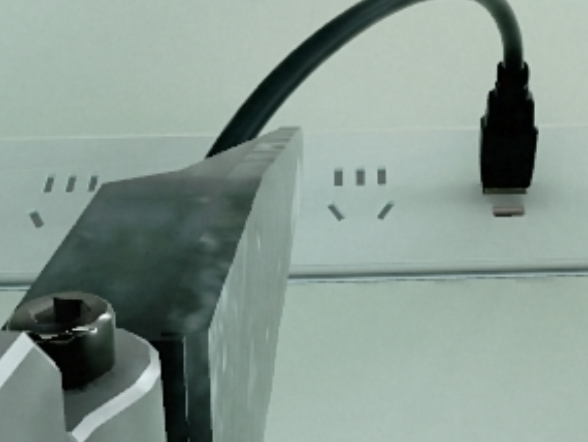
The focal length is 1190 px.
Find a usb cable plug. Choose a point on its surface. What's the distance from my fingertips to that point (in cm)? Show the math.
Where the fingertips would meet: pixel (451, 160), depth ≈ 12.7 cm
Usb cable plug: pixel (502, 160), depth ≈ 33.3 cm
Ahead = object depth - fingertip depth = 33.3 - 12.7 = 20.6 cm
Right of the fingertips ≈ 2.2 cm
Down from the fingertips ≈ 2.0 cm
Total distance = sqrt(ahead^2 + right^2 + down^2) = sqrt(20.6^2 + 2.2^2 + 2.0^2) = 20.8 cm
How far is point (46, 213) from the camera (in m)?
0.337
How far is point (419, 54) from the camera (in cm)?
40.3
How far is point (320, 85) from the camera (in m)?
0.389
